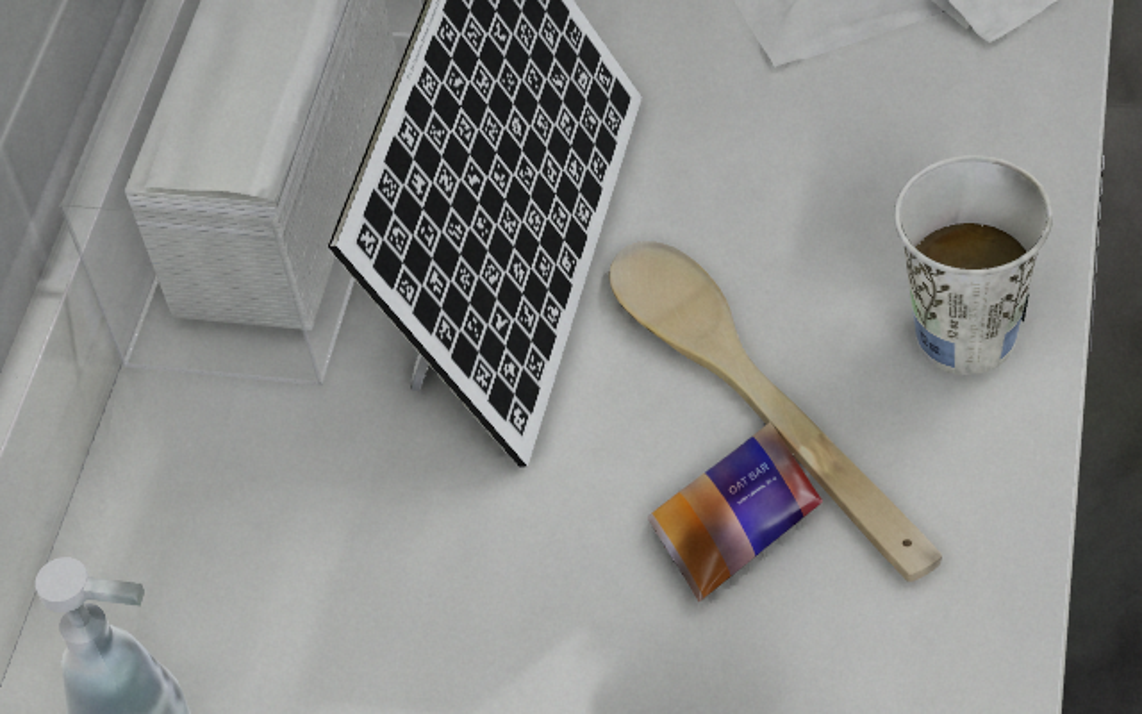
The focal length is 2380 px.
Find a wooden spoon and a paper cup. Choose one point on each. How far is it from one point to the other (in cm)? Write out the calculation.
Wooden spoon: at (664, 277), depth ≈ 149.6 cm
Paper cup: at (959, 247), depth ≈ 141.5 cm
Gap in the image plane ≈ 17.2 cm
Depth gap = 149.6 − 141.5 = 8.1 cm
Distance = √(gap in the image plane² + depth gap²) = √(17.2² + 8.1²) = 19.0 cm
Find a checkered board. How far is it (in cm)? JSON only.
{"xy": [471, 179], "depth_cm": 141.5}
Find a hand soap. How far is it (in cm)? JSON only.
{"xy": [93, 661], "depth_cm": 121.7}
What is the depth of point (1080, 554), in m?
2.343
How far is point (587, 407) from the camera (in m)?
1.447
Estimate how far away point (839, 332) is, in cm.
146.4
